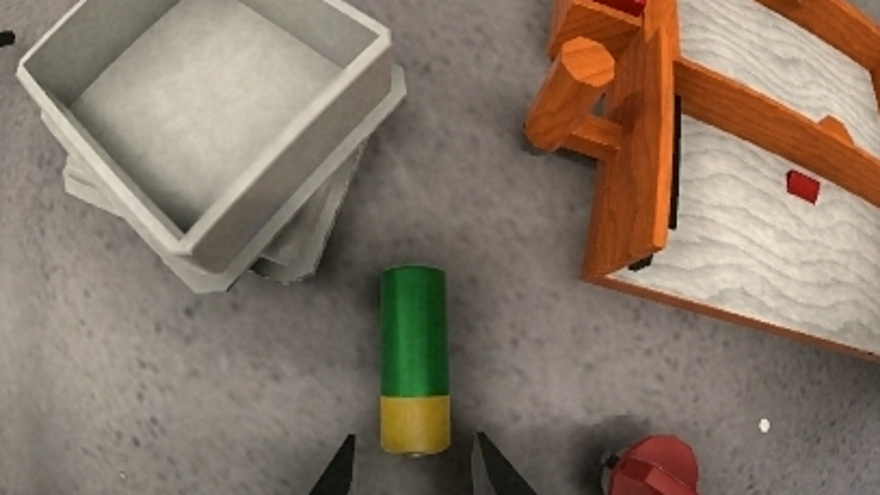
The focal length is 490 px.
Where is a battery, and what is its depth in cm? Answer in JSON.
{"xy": [407, 333], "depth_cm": 11.0}
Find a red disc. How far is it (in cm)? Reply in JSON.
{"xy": [643, 493], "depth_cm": 9.5}
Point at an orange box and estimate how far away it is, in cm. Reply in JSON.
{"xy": [712, 156], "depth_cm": 13.1}
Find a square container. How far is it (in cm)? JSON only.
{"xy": [156, 98], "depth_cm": 11.4}
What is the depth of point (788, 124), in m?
0.116
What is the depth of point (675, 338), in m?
0.125
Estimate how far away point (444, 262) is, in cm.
13.2
